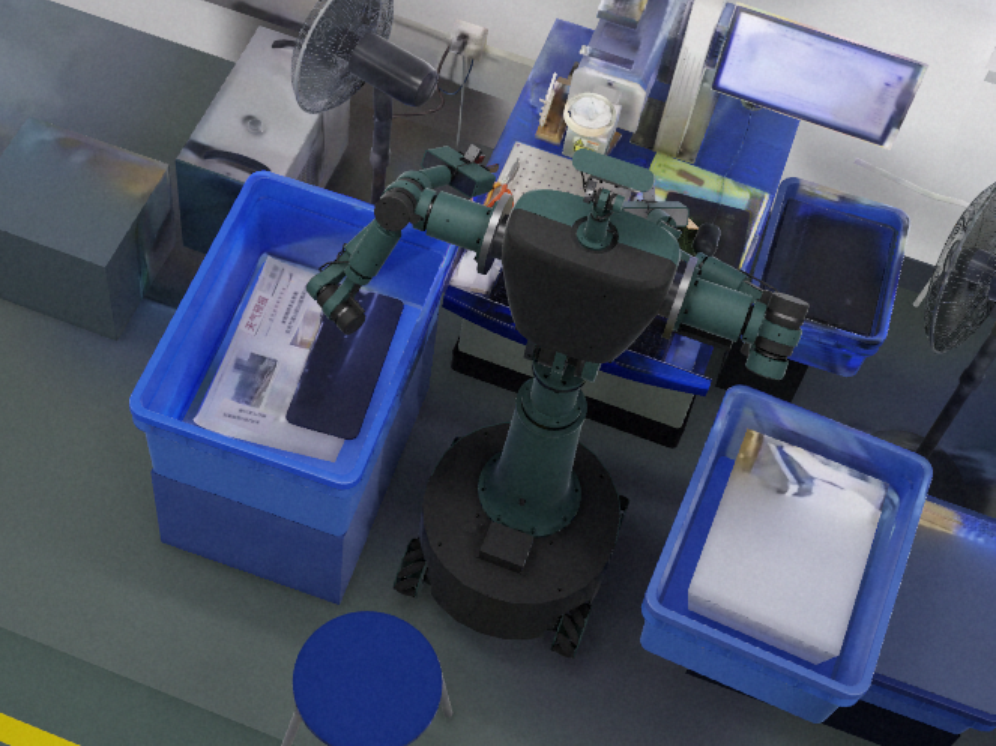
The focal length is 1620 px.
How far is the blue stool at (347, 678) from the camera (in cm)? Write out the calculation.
True size ≈ 31.9 cm
Opposite edges: (292, 678), (442, 678)
Size in pixels = 442 - 292 = 150 px
Distance = focal length · true size / size in pixels = 1620 · 31.9 / 150 = 344.5 cm
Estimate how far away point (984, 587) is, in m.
3.700
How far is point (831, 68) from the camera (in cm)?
359.3
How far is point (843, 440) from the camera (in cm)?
364.2
